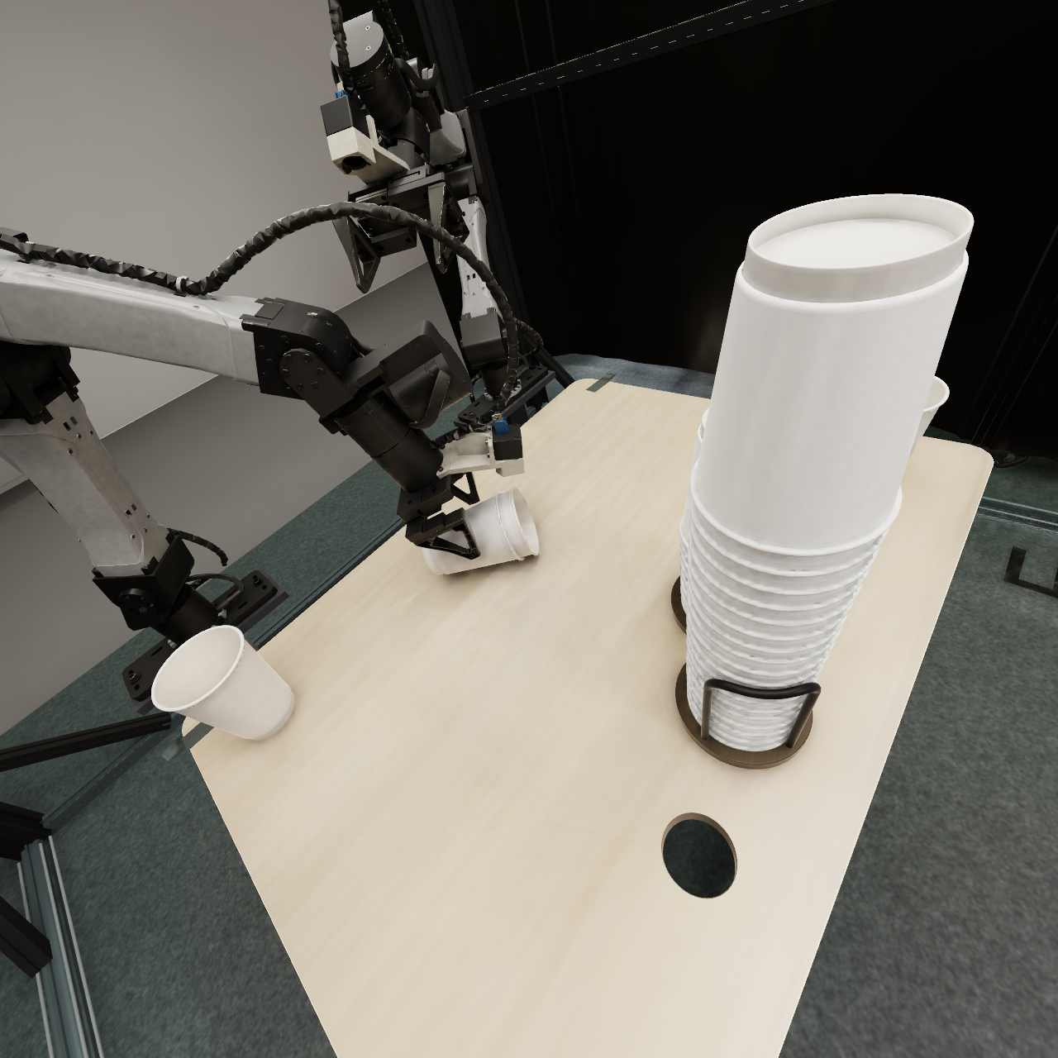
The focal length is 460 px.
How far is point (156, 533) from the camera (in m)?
0.523
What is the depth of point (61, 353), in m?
0.407
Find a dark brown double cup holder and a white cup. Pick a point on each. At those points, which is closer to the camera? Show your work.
Dark brown double cup holder: pixel (758, 760), depth ≈ 35.9 cm
White cup: pixel (521, 536), depth ≈ 52.8 cm
Depths: 35.9 < 52.8
Closer to the camera: dark brown double cup holder
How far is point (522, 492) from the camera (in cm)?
67.9
